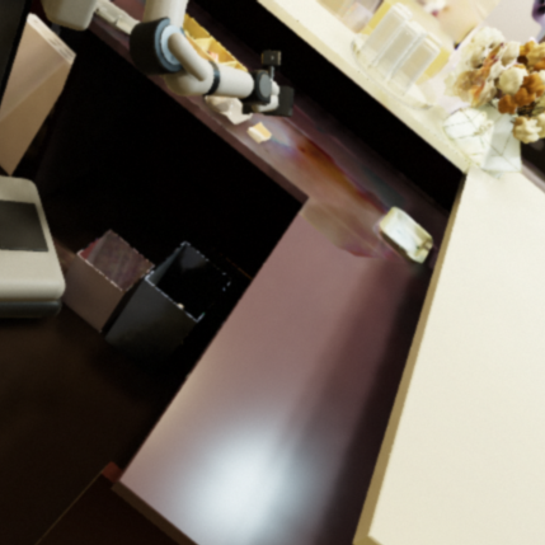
> Any idea how wide the black bin is?
roughly 0.21 metres
> How long is the black bin?
Best guess, 0.42 metres.
> Compute the depth of the clear tray @ (424, 97) in camera coordinates.
1.86 metres or so.
> closer to camera: the drinking glass @ (394, 52) or the black bin?
The nearer one is the drinking glass.
> dist the clear tray @ (424, 97) to the black bin @ (174, 282)?
roughly 1.03 metres
